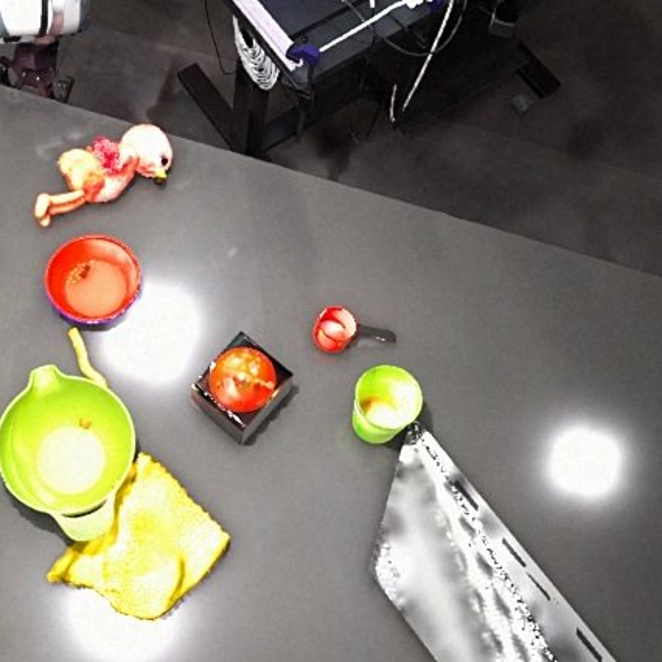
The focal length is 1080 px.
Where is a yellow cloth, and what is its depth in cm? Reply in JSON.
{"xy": [135, 563], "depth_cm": 143.8}
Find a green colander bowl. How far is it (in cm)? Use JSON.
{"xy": [103, 454], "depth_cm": 152.1}
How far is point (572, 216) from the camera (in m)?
2.711
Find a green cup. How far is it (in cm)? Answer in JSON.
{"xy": [384, 392], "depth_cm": 152.8}
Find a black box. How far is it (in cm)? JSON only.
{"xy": [260, 375], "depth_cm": 145.4}
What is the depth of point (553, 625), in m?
1.392
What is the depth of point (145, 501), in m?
1.465
